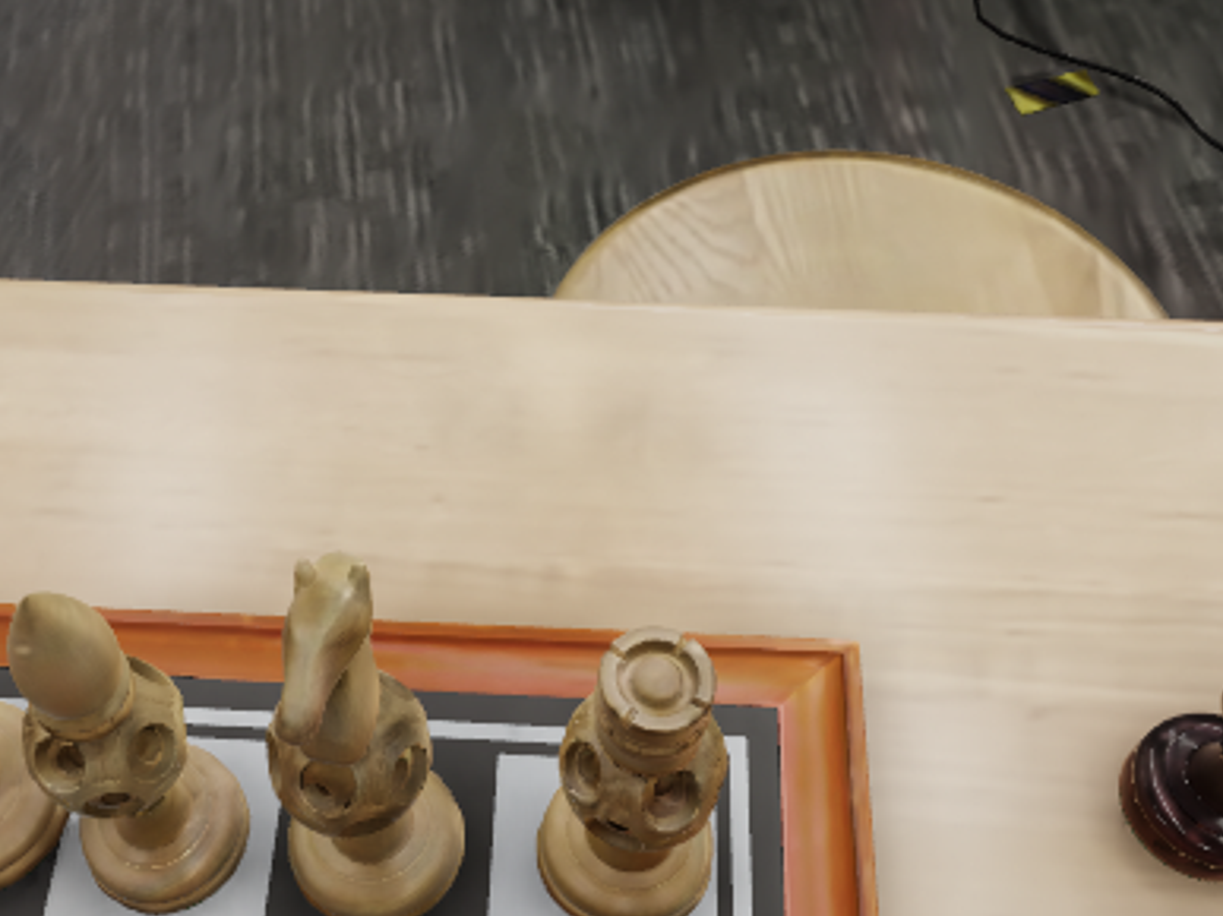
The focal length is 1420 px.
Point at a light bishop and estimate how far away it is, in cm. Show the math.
Location: (150, 781)
Edges: (44, 795), (182, 703)
Size in pixels = sqrt((182 - 44)^2 + (795 - 703)^2) = 166 px
Real size: about 2.4 cm
Distance = focal length * real size / size in pixels = 1420 * 2.4 / 166 = 20.5 cm
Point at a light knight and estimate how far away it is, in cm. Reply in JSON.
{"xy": [333, 696], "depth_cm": 19.7}
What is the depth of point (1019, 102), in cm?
174.0
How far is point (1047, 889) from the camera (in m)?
0.266
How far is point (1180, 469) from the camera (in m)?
0.312
